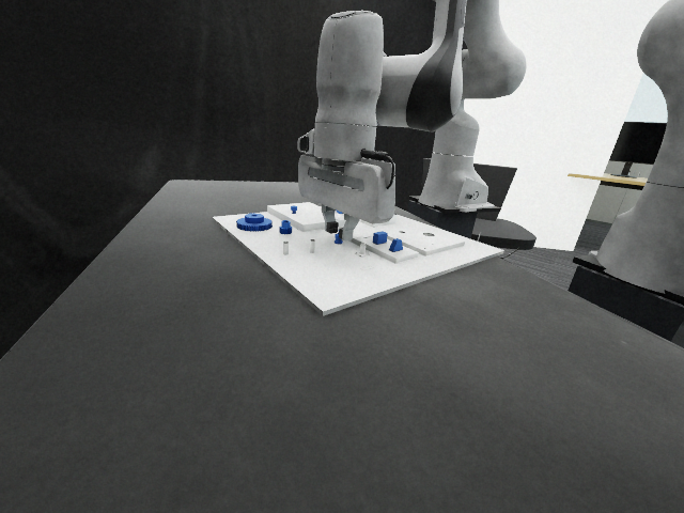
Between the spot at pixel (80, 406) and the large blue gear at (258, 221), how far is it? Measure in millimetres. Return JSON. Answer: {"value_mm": 374}
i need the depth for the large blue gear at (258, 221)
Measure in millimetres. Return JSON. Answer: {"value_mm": 534}
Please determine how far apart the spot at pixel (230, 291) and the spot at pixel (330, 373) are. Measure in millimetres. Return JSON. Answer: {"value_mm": 167}
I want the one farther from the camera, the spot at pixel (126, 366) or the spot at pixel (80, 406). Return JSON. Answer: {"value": "spot at pixel (126, 366)"}
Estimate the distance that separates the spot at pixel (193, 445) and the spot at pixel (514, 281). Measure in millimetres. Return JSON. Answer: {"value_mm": 422}
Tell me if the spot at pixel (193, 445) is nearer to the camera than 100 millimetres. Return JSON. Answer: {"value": false}
